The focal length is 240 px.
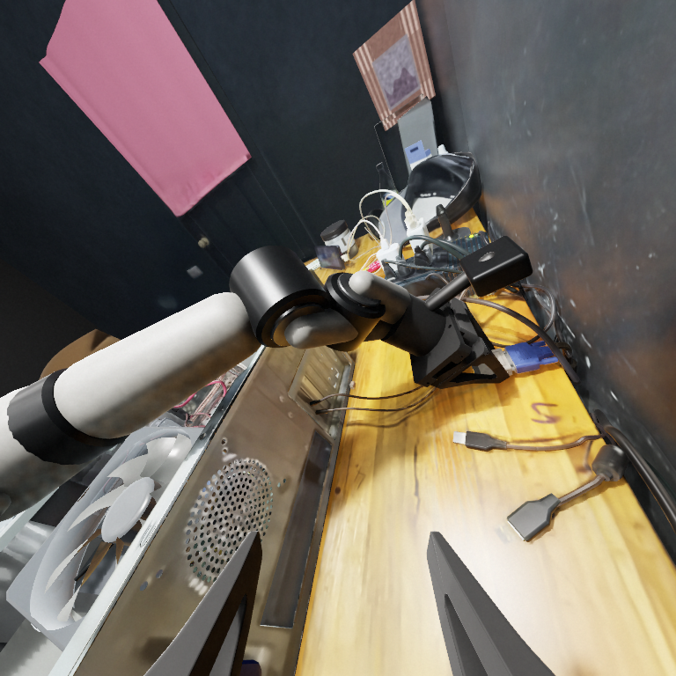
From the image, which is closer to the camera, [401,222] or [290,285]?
[290,285]

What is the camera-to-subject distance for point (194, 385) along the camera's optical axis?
172 millimetres

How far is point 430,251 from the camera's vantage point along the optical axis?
0.423m

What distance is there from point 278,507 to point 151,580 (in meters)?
0.102

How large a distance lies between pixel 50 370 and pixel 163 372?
1688mm

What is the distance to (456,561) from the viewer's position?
74mm

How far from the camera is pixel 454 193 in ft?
2.113

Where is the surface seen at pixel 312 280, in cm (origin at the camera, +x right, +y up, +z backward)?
(-1.8, 4.2, -17.8)

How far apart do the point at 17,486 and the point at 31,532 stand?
362mm

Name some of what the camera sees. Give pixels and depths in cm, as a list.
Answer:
- black power cord [660, 498]: 16.6 cm
- white charger [411, 219]: 40.5 cm

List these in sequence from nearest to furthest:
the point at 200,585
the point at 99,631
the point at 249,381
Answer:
1. the point at 99,631
2. the point at 200,585
3. the point at 249,381

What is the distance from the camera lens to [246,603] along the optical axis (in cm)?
7.5

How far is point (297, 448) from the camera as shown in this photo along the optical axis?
0.266 metres

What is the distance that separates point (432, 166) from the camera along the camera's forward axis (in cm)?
62.9

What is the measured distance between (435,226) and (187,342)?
24.48 inches

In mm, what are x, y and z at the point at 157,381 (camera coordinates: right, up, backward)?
(-116, -28, -157)

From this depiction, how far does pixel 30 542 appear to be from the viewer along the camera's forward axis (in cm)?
33.8

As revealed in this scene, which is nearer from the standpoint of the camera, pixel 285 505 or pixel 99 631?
pixel 99 631
